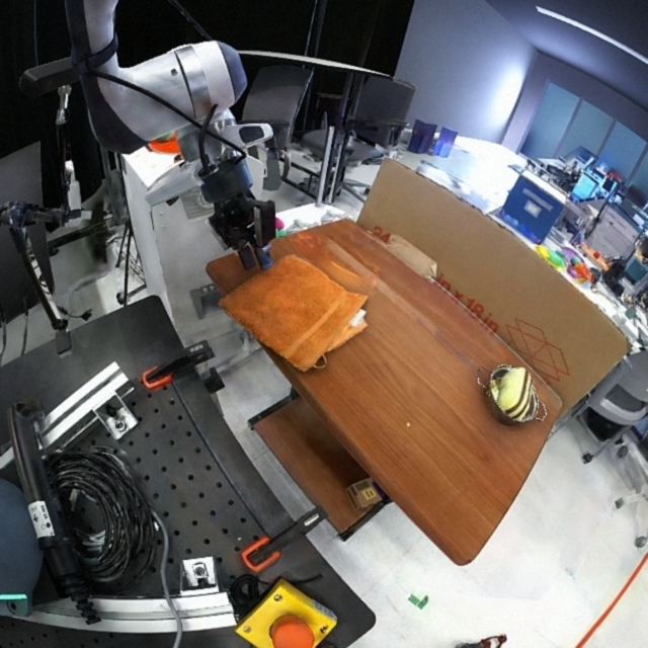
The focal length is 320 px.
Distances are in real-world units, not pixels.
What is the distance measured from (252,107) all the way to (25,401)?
6.228 feet

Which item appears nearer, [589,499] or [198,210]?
[198,210]

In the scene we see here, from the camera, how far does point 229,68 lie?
0.785ft

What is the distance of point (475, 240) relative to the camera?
51.2cm

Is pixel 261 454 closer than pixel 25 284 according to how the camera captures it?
No

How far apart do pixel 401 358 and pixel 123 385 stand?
0.385m

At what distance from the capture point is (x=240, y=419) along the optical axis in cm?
108.8

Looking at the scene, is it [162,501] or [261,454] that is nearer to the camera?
[162,501]

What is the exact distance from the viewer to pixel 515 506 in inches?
39.27

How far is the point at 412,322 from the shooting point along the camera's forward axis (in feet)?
1.659

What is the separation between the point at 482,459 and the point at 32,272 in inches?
27.07

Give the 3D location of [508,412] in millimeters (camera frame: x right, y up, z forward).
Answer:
(257, -123, 376)

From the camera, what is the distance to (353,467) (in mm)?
1005

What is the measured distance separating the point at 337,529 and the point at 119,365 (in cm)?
82.0

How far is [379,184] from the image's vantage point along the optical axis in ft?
2.000

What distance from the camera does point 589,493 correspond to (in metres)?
1.042

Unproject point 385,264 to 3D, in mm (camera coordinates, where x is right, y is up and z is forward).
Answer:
(118, 115, 595)
